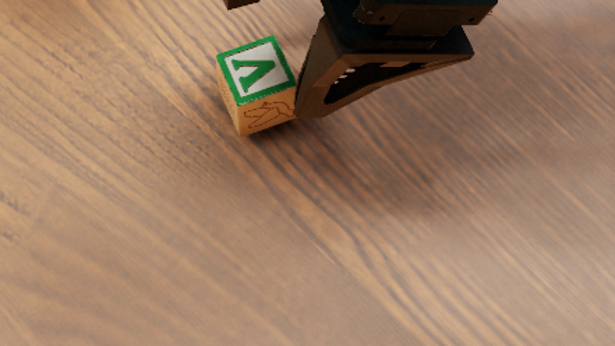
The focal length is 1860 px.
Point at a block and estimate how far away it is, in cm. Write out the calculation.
Position in the image: (262, 87)
Endpoints: (242, 44), (272, 125)
Apparent size = sqrt((272 - 242)^2 + (125 - 44)^2) = 86 px
Real size ≈ 4.0 cm
Distance = focal length * real size / apparent size = 1860 * 4.0 / 86 = 86.5 cm
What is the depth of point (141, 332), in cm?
81.6
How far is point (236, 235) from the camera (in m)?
0.835
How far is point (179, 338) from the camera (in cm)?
81.3
